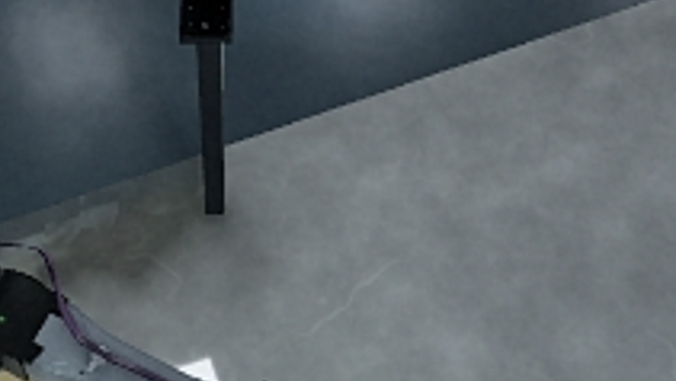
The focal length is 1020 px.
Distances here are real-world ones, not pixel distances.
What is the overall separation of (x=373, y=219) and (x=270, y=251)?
0.23 meters

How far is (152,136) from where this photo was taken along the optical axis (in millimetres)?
2268

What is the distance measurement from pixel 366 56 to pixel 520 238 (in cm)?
55.5

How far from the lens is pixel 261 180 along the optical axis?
223.8 centimetres

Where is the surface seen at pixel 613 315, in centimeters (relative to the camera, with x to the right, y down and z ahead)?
(54.0, 25.1, 216.1)

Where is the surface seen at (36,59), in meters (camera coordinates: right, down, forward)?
(-0.713, -0.315, 2.343)

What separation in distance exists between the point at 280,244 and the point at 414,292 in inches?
11.54

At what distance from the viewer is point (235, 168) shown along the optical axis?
2.25 m

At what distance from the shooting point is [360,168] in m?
2.28

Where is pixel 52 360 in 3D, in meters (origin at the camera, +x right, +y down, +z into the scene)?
(-0.226, 0.135, 0.783)

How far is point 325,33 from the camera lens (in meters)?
2.45

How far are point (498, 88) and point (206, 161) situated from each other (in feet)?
2.50

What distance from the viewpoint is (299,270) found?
214.2 centimetres

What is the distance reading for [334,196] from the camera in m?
2.23

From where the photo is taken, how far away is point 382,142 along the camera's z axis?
2.31 m

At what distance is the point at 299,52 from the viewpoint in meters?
2.41
